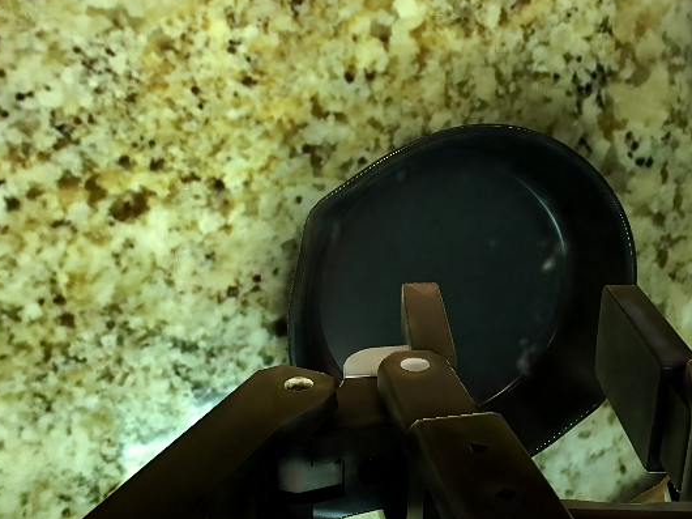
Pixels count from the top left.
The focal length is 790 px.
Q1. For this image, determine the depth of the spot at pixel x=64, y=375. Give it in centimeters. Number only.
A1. 31.4

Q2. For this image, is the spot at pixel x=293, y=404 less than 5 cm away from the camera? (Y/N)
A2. N

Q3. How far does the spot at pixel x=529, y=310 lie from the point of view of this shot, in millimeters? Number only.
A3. 369

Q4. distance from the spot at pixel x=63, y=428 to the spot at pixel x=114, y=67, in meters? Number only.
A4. 0.144

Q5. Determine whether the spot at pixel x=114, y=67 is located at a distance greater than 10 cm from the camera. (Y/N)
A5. Y

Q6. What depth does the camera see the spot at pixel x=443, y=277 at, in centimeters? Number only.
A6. 35.0

